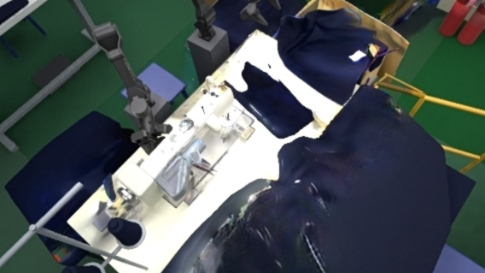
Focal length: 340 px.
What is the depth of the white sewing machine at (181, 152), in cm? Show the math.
Physical span: about 49.7 cm
Endpoints: (139, 199), (233, 97)
Span in the image = sqrt((233 - 139)^2 + (199 - 97)^2) = 139 px
Distance = focal length * physical span / span in the image = 340 * 49.7 / 139 = 121.6 cm
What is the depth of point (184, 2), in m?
2.697
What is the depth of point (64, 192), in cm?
151.4
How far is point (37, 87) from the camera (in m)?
2.447
